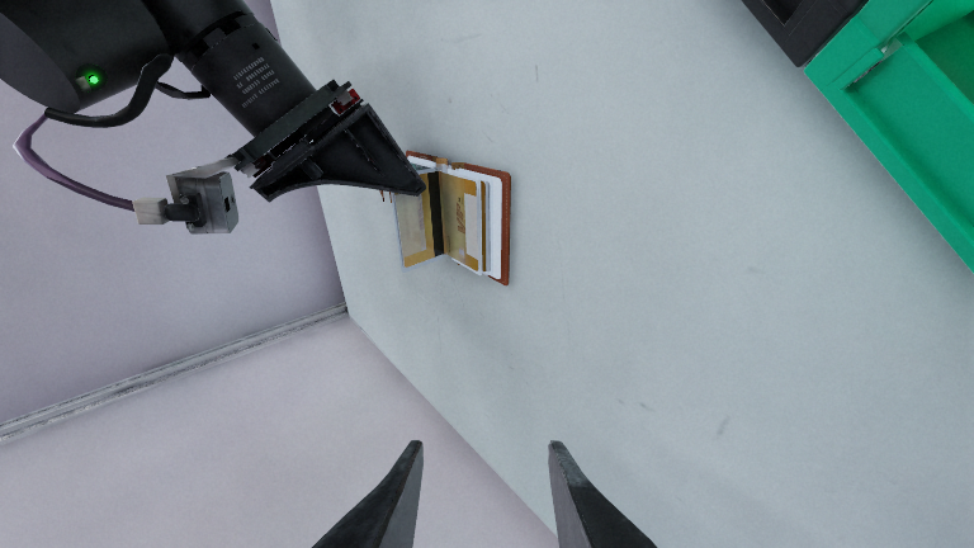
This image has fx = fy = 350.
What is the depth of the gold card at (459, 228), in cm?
34.6
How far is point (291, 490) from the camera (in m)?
0.497
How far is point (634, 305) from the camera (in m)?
0.229
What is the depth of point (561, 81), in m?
0.221
